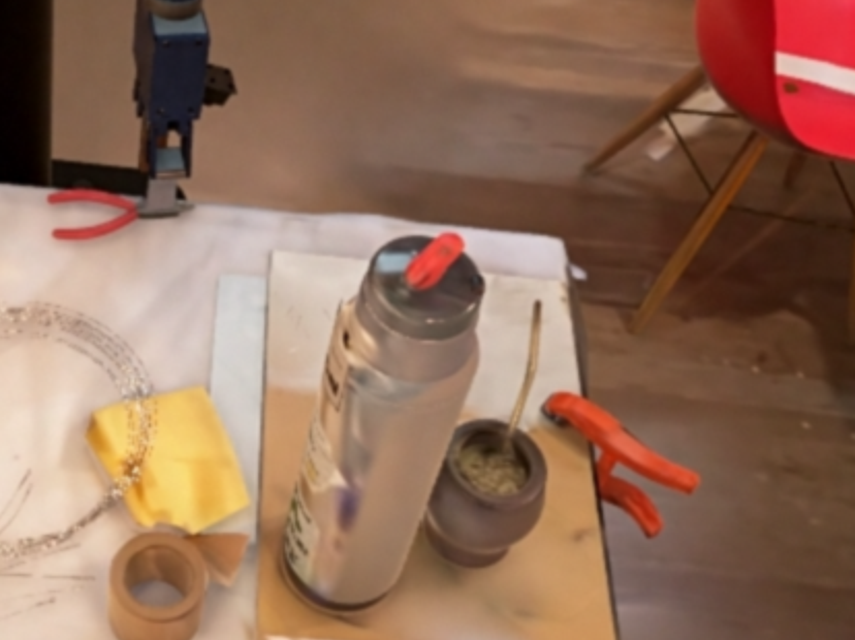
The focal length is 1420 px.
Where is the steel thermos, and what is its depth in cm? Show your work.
Location: (376, 490)
Opposite edges: (309, 428), (437, 473)
Apparent size = √((437 − 309)² + (473 − 428)²) = 136 px
Physical size ≈ 7.9 cm
Distance = focal length × physical size ÷ apparent size = 1420 × 7.9 ÷ 136 = 82.5 cm
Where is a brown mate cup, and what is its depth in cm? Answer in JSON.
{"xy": [490, 510], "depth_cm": 91.7}
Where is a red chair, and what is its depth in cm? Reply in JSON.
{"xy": [837, 60], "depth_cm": 222.8}
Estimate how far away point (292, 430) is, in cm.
104.2
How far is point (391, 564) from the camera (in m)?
0.908
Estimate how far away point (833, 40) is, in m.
2.258
